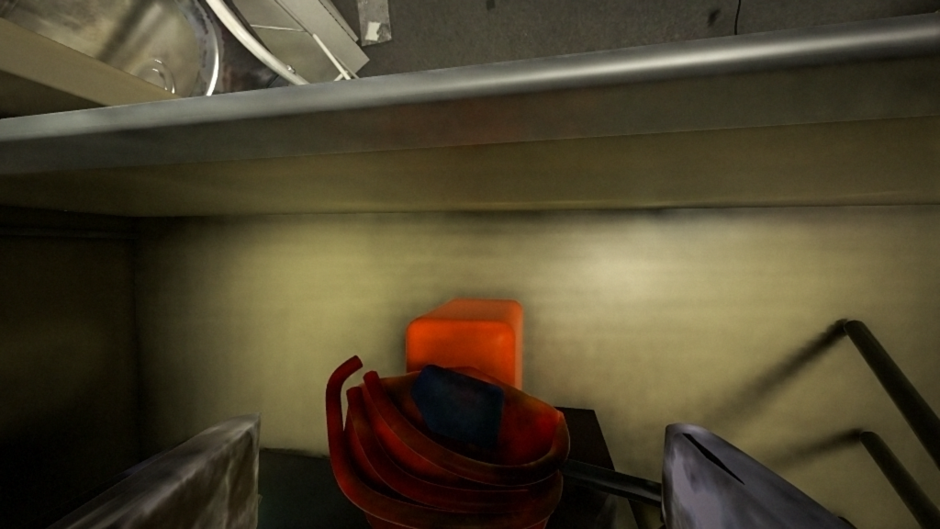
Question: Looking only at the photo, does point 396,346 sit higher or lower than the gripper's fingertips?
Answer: Point 396,346 is higher in the photo.

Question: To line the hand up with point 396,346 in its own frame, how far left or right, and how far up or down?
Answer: Aligning the claw with point 396,346 in the gripper frame takes 5.7 cm to the left and 2.2 cm down.

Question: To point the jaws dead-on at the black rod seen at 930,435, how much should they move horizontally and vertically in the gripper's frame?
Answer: Move 18.9 cm to the right and 2.6 cm down.

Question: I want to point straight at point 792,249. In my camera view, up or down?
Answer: Move the hand up.

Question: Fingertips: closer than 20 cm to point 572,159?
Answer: Yes.

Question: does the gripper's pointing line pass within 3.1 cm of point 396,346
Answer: No.

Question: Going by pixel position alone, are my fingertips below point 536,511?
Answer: No.

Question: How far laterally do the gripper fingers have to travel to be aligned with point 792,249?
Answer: For point 792,249: 20.9 cm to the right.

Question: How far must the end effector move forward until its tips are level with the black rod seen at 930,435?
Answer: Roughly 5.3 cm.

